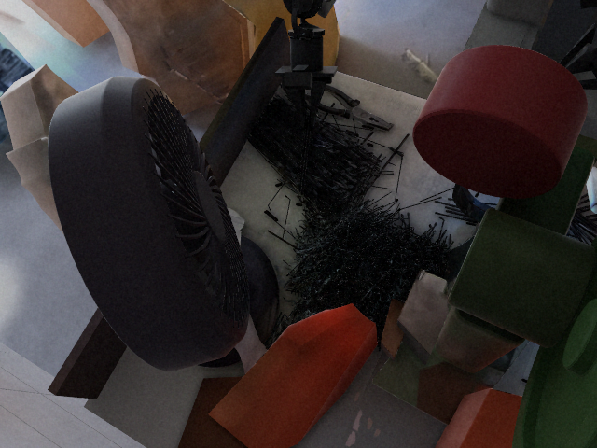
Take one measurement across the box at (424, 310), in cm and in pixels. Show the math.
Physical span ≈ 11.4 cm
Endpoints: (409, 347), (439, 277)
Apparent span = √((439 − 409)² + (347 − 277)²) = 76 px
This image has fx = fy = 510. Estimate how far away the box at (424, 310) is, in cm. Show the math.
Depth = focal length × physical span ÷ apparent span = 510 × 11.4 ÷ 76 = 76.5 cm
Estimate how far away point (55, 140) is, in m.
0.480
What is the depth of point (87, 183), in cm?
45.4
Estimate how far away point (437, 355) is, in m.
0.746
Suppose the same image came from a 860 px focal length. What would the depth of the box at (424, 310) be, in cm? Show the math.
Depth = focal length × physical span ÷ apparent span = 860 × 11.4 ÷ 76 = 129.0 cm
